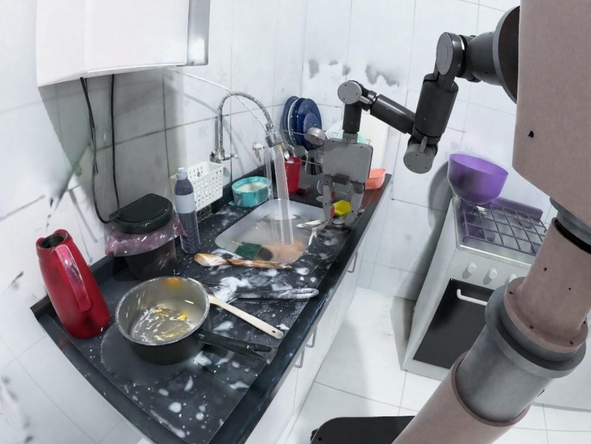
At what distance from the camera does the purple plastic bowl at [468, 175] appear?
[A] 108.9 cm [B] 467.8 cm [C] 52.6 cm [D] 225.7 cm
A

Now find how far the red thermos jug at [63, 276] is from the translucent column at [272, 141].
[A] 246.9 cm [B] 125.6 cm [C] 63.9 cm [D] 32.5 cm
C

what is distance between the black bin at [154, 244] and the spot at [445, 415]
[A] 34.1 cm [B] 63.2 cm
B

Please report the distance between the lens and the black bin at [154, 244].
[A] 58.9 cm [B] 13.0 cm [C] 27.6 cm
A

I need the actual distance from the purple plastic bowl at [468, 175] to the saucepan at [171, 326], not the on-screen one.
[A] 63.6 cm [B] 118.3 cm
B

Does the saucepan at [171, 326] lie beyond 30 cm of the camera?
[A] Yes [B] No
A

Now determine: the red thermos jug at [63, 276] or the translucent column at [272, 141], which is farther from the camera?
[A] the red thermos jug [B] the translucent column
B

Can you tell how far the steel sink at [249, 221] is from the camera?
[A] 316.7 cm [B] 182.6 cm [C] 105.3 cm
C

